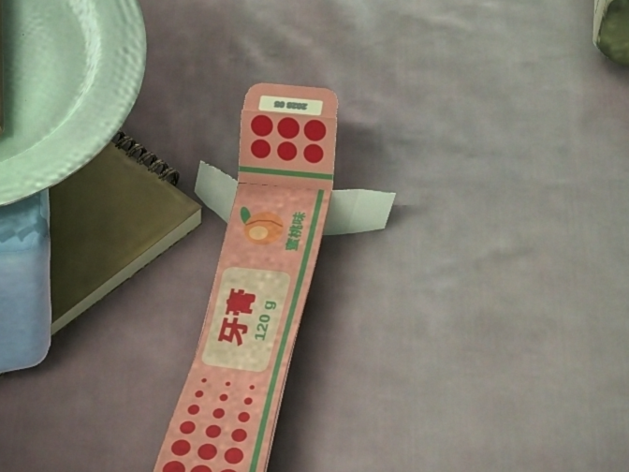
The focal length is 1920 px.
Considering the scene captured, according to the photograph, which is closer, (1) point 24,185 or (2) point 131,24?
(1) point 24,185

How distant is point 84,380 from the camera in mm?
847

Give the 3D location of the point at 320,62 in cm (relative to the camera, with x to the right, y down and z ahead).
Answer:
(0.3, -8.7, 96.5)

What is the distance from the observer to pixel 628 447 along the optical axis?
0.840m

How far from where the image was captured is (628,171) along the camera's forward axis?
3.059 feet

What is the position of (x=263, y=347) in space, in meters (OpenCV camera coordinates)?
(-0.022, 0.048, 0.820)

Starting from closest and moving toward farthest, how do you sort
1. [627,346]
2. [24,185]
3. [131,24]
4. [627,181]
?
1. [24,185]
2. [131,24]
3. [627,346]
4. [627,181]

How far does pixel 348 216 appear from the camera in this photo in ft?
2.925

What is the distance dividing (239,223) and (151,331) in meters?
0.063

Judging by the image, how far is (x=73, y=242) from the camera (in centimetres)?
87.5

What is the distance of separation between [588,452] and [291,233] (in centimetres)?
16.2

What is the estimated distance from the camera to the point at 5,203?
758mm

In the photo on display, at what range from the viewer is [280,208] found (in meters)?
0.866

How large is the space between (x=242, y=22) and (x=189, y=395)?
0.245 meters

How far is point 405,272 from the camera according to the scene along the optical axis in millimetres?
890

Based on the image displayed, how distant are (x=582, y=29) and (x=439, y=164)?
0.393 feet

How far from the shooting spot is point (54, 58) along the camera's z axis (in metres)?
0.822

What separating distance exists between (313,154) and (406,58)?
124mm

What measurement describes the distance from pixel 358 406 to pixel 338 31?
22.3 centimetres

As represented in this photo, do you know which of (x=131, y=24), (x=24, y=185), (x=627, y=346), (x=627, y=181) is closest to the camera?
(x=24, y=185)

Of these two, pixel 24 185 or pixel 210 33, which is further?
pixel 210 33

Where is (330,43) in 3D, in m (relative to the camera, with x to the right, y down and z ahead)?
(0.008, -0.097, 0.973)

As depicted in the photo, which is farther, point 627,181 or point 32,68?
point 627,181
